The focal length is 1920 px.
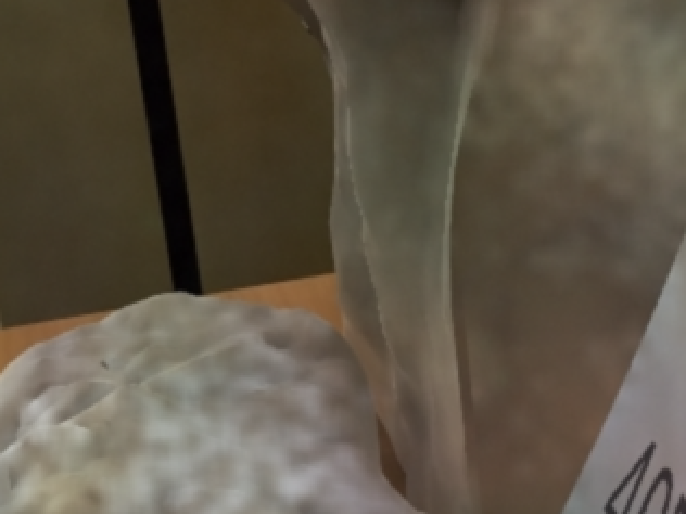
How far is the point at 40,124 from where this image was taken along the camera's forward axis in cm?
144.0

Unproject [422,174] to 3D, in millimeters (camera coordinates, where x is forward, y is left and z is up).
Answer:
(460, -19, 20)

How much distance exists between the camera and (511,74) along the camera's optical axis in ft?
1.304

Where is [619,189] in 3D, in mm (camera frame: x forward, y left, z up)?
(412, -59, 14)

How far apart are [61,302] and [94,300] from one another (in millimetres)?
26

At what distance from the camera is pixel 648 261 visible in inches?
16.50

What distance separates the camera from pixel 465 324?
409mm

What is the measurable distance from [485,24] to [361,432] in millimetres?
113

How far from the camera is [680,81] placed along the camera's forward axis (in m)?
0.415

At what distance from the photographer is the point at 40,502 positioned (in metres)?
0.403

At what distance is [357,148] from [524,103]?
90 mm

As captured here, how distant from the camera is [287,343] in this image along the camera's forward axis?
1.619 ft

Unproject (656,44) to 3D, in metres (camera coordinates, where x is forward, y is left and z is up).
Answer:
(0.411, -0.067, 0.045)

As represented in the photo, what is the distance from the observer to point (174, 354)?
486 millimetres

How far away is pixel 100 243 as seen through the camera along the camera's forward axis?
1.492m

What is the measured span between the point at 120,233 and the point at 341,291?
971mm

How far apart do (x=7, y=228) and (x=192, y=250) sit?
230 millimetres

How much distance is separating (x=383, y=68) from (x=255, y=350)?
78 millimetres
